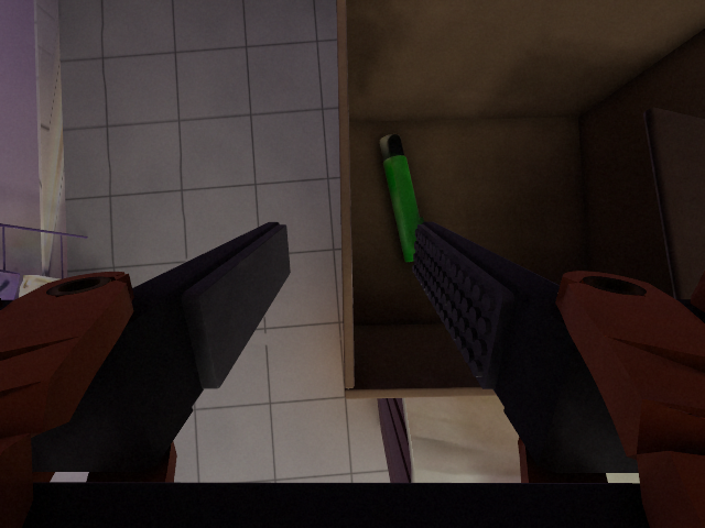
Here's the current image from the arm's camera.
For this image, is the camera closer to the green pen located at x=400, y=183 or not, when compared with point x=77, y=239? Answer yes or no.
yes
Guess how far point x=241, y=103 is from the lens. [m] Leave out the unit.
1.29
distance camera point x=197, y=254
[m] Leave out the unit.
1.26
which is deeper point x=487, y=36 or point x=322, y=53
point x=322, y=53
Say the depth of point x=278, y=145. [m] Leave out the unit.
1.28
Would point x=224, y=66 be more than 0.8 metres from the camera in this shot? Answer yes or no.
yes
